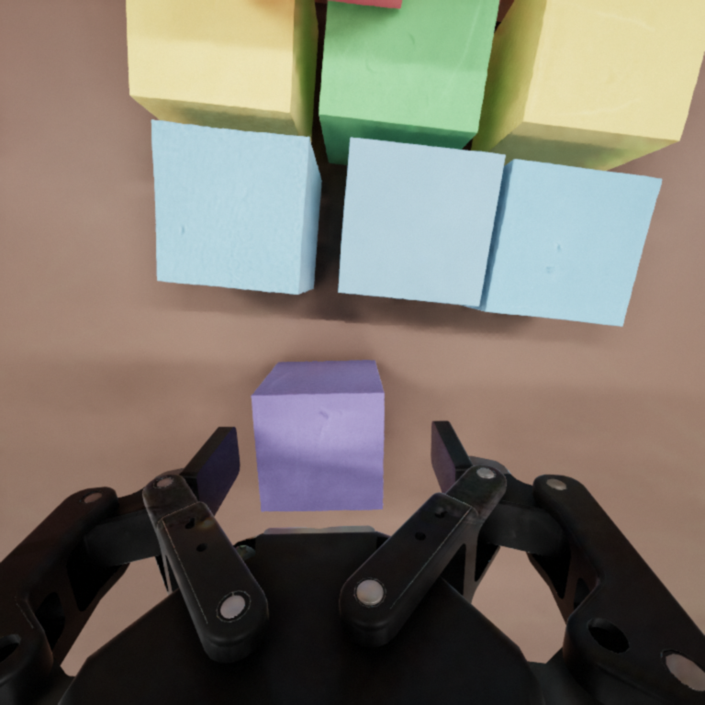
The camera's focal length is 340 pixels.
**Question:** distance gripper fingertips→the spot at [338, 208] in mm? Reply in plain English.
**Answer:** roughly 123mm

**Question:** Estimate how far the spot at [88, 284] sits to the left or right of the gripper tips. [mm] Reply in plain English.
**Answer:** Should be 148mm to the left.

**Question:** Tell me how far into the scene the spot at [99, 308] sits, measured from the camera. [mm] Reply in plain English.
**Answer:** The depth is 204mm.

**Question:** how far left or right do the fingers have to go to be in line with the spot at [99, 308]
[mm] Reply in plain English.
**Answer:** Probably 144mm to the left.

